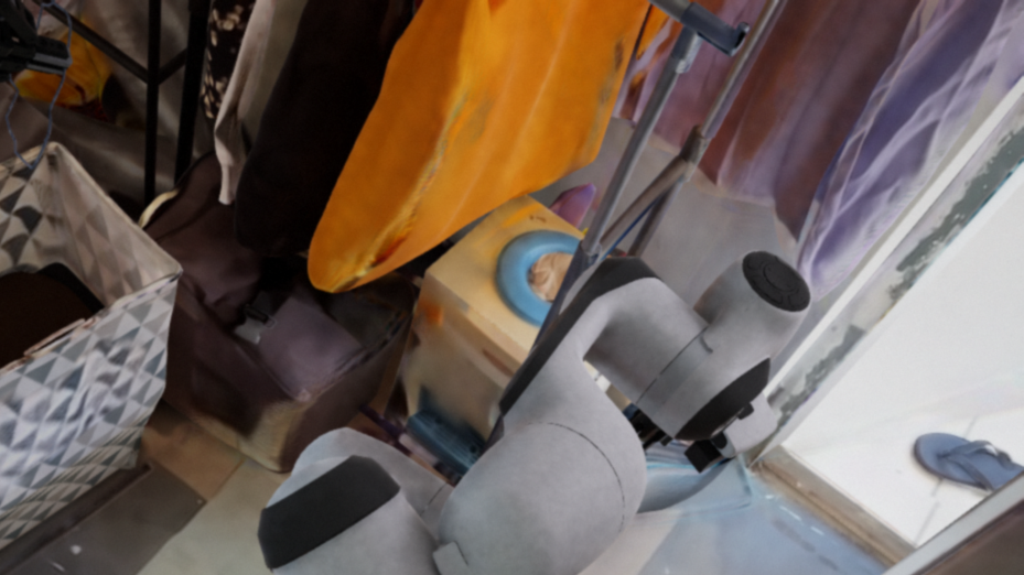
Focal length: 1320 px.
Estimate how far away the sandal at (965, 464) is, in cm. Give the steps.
Actual size ≈ 8.7 cm
Edge pixels: (959, 486), (972, 441)
Apparent size = √((972 − 959)² + (486 − 441)²) = 47 px
Depth = focal length × actual size ÷ apparent size = 1320 × 8.7 ÷ 47 = 244.3 cm
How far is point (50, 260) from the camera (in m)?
1.89
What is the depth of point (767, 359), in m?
1.16
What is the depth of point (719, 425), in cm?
113.2
